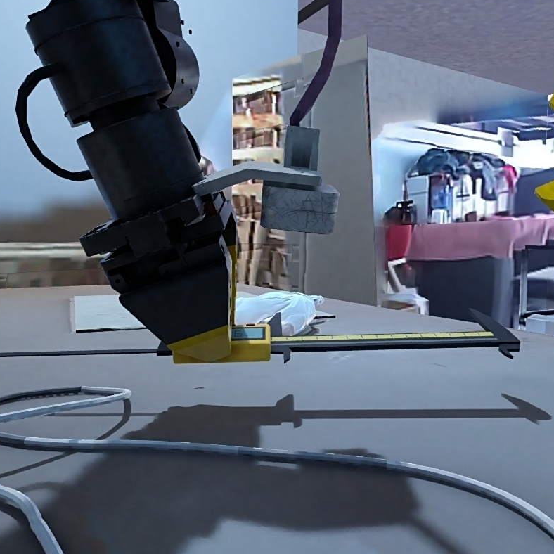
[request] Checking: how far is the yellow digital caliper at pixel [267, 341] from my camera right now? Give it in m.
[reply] 0.303
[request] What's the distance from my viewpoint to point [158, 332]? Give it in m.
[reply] 0.266
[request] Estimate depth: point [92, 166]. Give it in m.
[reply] 0.261
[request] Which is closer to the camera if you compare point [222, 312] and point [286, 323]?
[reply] point [222, 312]
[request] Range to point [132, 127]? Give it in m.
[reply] 0.248
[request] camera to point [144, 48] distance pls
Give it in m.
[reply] 0.250
